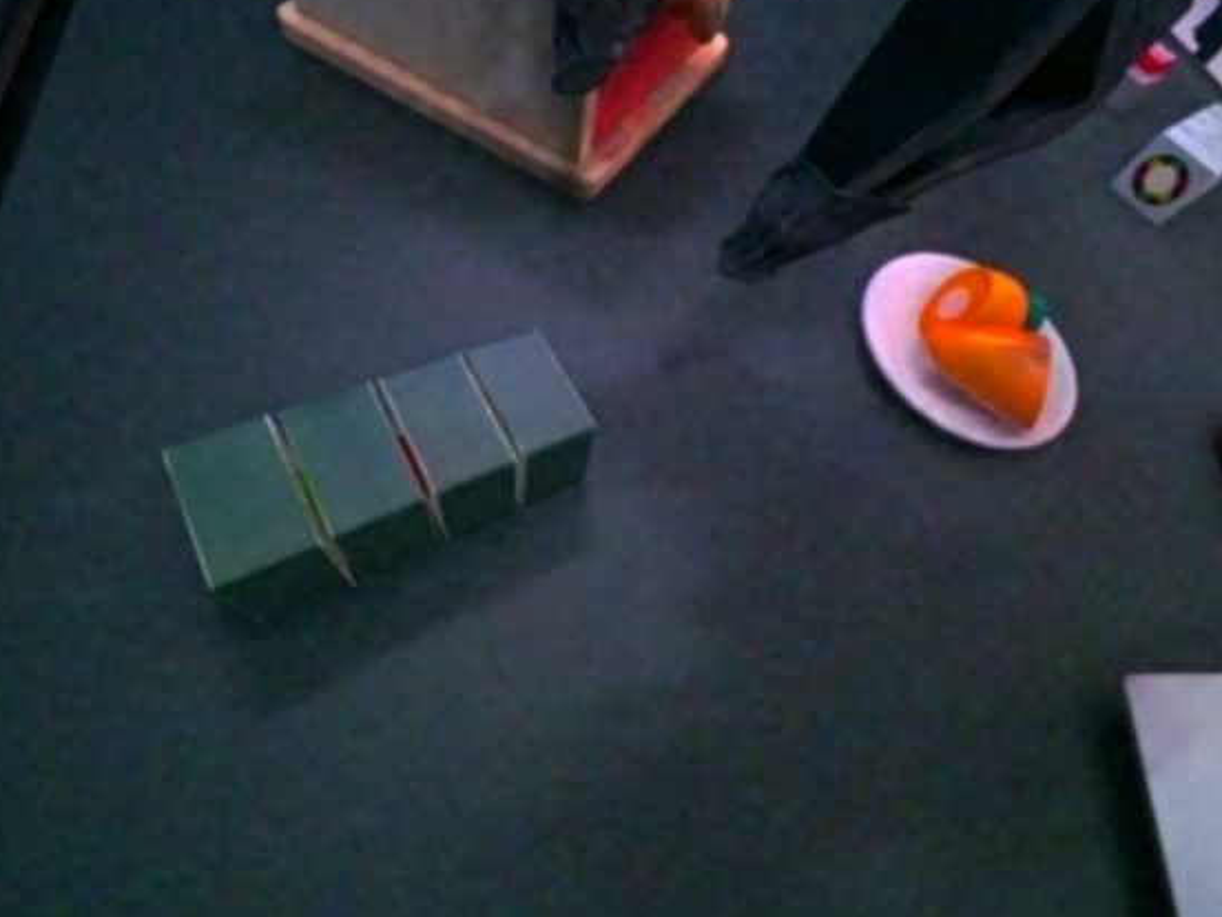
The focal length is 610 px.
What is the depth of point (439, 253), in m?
0.229
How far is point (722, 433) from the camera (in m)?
0.221
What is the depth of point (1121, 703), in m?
0.203
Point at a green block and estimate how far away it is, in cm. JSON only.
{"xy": [353, 419], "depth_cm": 15.1}
